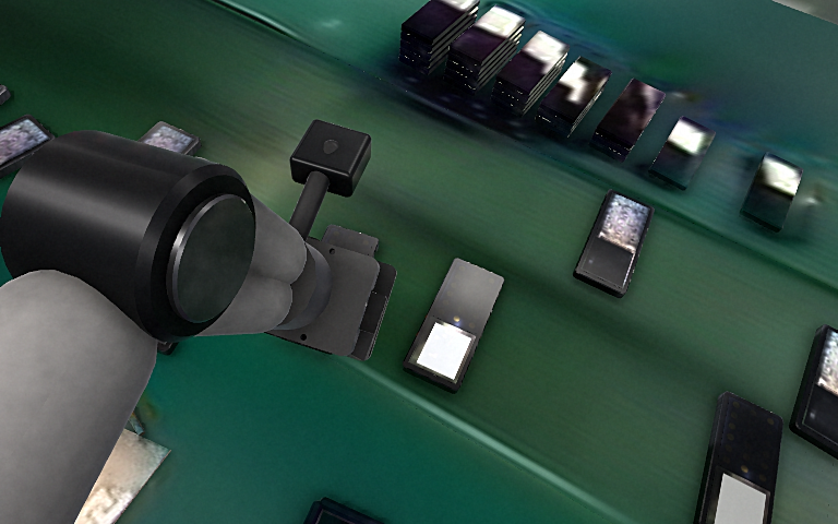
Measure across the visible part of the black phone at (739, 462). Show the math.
Actual size ≈ 5.7 cm
Edge pixels: (706, 456), (777, 470)
Apparent size = sqrt((777 - 706)^2 + (470 - 456)^2) = 72 px
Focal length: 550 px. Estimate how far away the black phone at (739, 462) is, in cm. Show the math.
Depth = focal length * actual size / apparent size = 550 * 5.7 / 72 = 43.5 cm
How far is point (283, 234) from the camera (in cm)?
28.2
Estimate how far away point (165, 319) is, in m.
0.176
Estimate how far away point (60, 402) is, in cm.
15.1
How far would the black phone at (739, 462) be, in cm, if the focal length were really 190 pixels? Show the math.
Depth = focal length * actual size / apparent size = 190 * 5.7 / 72 = 15.0 cm
